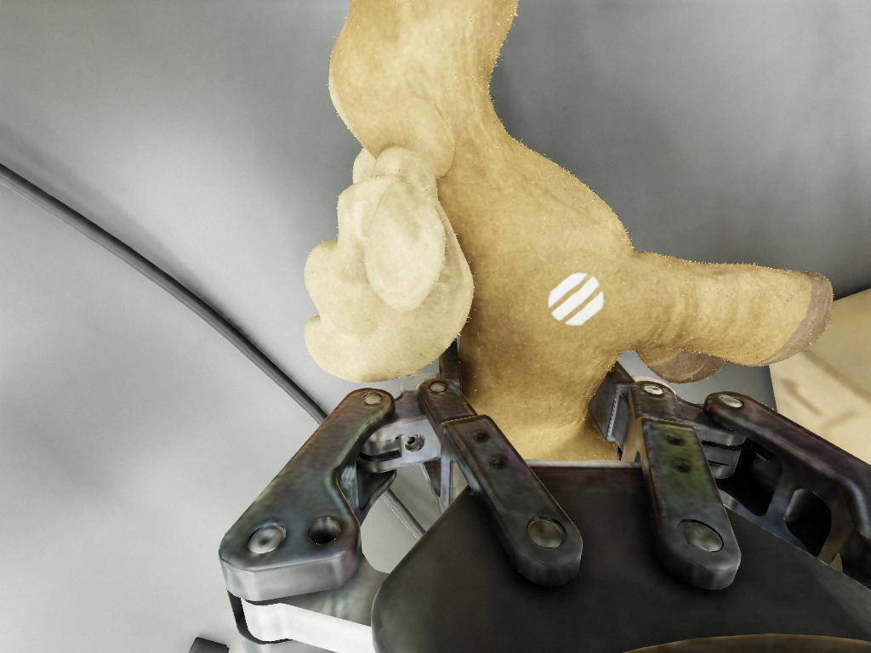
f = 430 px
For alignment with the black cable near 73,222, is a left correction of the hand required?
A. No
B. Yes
B.

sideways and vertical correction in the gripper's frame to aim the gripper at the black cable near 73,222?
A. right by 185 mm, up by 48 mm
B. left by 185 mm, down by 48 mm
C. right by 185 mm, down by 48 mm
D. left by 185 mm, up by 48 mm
D.

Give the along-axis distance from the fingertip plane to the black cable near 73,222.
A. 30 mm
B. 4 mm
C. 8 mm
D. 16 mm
A.

